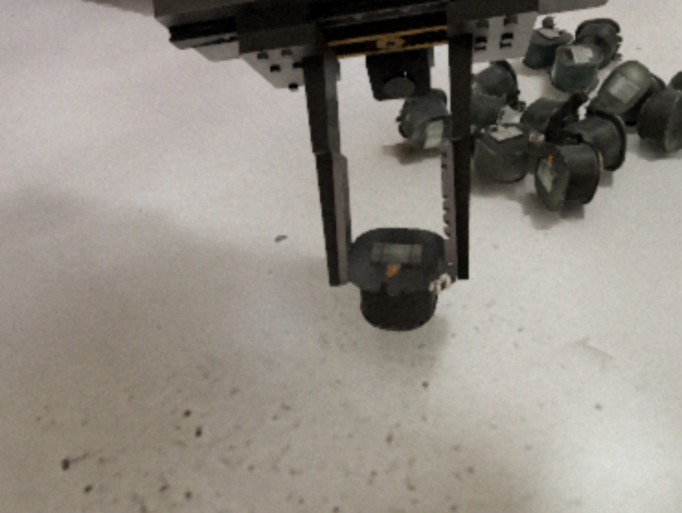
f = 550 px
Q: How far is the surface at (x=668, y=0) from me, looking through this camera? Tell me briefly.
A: The camera sees the surface at (x=668, y=0) at a depth of 51.9cm.
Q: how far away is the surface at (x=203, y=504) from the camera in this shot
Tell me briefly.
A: The estimated depth of the surface at (x=203, y=504) from the camera is 18.2cm.
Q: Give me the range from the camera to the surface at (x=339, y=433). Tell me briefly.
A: The depth of the surface at (x=339, y=433) is 20.0cm.
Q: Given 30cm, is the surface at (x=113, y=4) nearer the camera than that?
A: no
